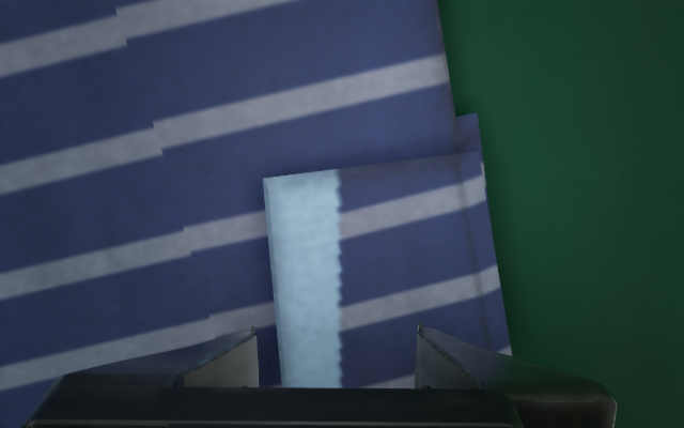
<question>Please estimate the fingertips' distance from the point at (239, 51).
1) 26 cm
2) 4 cm
3) 14 cm
4) 8 cm</question>
<answer>4</answer>
<question>State the gripper-frame displacement from the fingertips to the point at (502, 71).
1) 4 cm right; 7 cm down; 2 cm forward
2) 4 cm left; 7 cm down; 2 cm forward
3) 4 cm left; 7 cm up; 2 cm forward
4) 4 cm right; 7 cm up; 2 cm forward</question>
<answer>4</answer>
<question>which way to nudge the arm for the point at (283, 303), left or right
1) left
2) right</question>
<answer>1</answer>
<question>In the wrist-mounted camera's picture, how far above or below the tool's aim does the point at (283, 303) appear in cm? A rough figure will do.</question>
<answer>1 cm up</answer>
